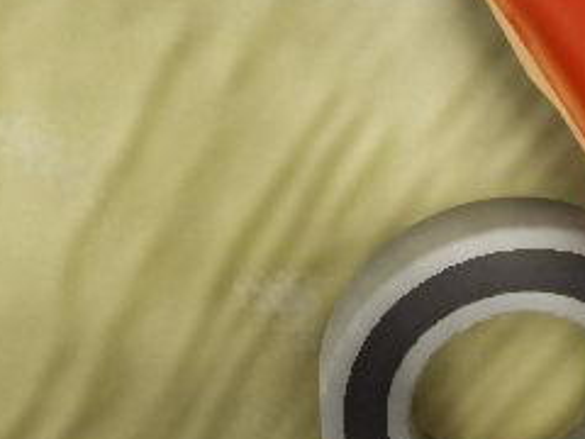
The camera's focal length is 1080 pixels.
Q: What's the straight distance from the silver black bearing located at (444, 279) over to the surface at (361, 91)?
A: 27 mm
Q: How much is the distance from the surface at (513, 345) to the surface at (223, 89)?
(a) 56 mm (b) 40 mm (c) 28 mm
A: (a)
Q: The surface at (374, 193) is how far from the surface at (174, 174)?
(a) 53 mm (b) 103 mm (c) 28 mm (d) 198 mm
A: (c)
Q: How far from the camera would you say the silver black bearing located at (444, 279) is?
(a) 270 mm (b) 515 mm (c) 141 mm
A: (c)
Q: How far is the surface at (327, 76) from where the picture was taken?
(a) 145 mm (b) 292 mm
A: (a)
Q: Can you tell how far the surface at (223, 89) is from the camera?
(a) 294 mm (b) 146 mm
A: (b)
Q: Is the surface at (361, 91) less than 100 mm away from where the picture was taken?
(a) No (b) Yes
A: (a)
